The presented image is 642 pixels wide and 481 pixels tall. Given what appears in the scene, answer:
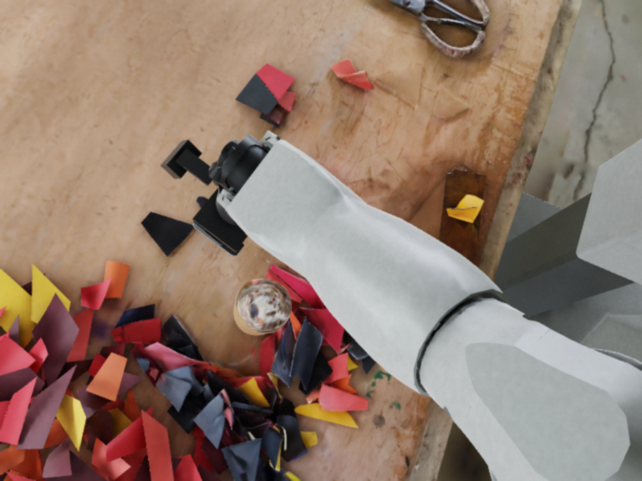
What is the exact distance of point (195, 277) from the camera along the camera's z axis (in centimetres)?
90.3

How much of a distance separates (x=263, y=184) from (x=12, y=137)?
1.589ft

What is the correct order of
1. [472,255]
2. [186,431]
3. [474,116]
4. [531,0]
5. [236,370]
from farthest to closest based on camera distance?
[531,0] > [474,116] > [472,255] > [236,370] > [186,431]

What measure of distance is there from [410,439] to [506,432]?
53.9 cm

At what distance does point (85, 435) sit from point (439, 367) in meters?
0.55

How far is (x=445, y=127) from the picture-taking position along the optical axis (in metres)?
1.02

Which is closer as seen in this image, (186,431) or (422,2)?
(186,431)

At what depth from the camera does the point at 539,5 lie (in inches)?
43.81

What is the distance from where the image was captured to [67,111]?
3.066 ft

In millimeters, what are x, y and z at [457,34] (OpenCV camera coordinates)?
(222, -334, 1072)

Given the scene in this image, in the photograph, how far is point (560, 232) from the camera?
3.711 ft

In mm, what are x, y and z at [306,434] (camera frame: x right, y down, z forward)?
(-19, 256, 869)

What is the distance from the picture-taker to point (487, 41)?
1078 millimetres

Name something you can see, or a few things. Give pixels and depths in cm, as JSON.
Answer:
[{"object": "tan cylinder", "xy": [271, 301], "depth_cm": 78.7}, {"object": "tapered salmon scrap", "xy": [334, 401], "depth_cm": 88.3}, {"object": "long yellow scrap", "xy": [344, 418], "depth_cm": 88.2}, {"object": "long black scrap", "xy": [307, 353], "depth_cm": 88.3}, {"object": "creased yellow scrap", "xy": [471, 205], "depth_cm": 98.4}, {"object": "dark scrap", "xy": [285, 366], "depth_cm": 87.2}]

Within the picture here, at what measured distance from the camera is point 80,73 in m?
0.95

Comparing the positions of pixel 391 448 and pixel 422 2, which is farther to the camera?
pixel 422 2

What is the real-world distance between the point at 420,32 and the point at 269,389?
23.96 inches

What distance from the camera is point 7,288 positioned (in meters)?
0.85
